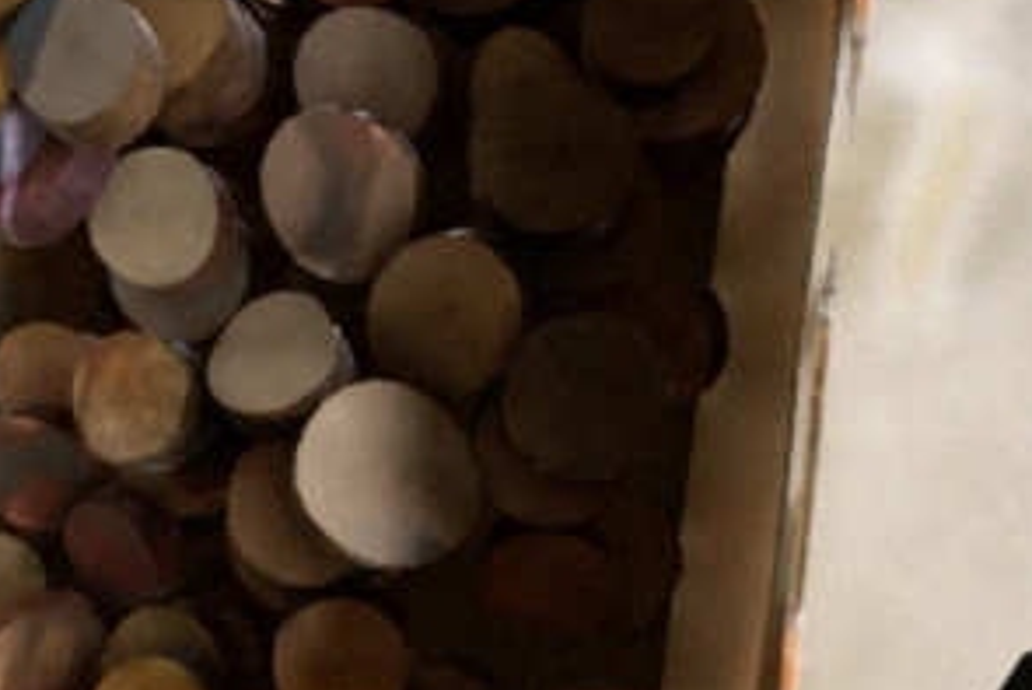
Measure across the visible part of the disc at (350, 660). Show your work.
Actual size ≈ 5.2 cm
Opposite edges: (273, 660), (412, 660)
Size in pixels = 412 − 273 = 139 px
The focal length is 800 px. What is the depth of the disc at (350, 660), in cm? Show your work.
Distance = focal length × actual size / size in pixels = 800 × 5.2 / 139 = 29.9 cm
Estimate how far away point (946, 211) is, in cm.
21.2
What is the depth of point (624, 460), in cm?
26.0
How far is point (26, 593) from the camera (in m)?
0.350
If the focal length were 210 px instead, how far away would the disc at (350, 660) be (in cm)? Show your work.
Distance = focal length × actual size / size in pixels = 210 × 5.2 / 139 = 7.9 cm
